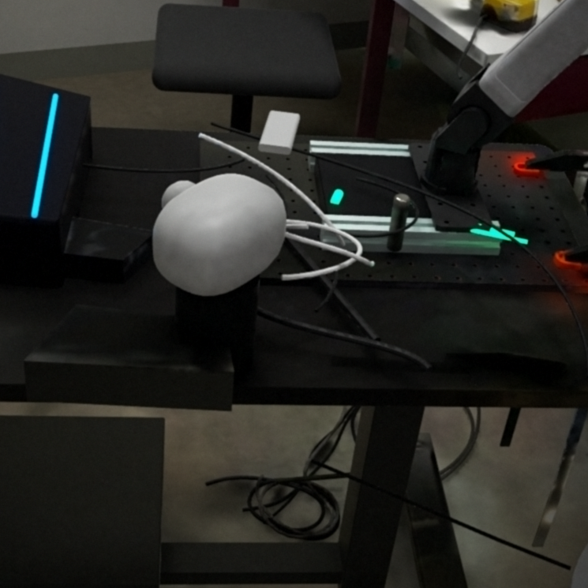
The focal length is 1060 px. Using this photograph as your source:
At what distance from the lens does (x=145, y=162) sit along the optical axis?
1368 millimetres

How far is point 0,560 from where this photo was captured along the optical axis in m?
1.520

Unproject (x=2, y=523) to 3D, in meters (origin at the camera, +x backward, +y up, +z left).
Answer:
(-1.573, -0.338, 0.429)

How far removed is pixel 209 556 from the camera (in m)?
1.670

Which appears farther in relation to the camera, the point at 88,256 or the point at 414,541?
the point at 414,541

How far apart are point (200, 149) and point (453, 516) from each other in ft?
3.166

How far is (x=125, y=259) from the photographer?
114.4 centimetres

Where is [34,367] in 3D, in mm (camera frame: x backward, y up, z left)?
(-979, -68, 239)

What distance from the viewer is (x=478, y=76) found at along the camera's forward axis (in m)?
1.233

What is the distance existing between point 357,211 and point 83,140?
337 millimetres

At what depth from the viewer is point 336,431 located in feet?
7.128

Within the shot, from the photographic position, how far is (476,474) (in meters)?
2.109

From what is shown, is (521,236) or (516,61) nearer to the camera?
(516,61)

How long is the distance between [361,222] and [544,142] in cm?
206.0

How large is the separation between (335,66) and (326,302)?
1.429 meters

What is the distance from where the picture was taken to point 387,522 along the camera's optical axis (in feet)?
5.211

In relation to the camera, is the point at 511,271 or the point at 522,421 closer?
the point at 511,271
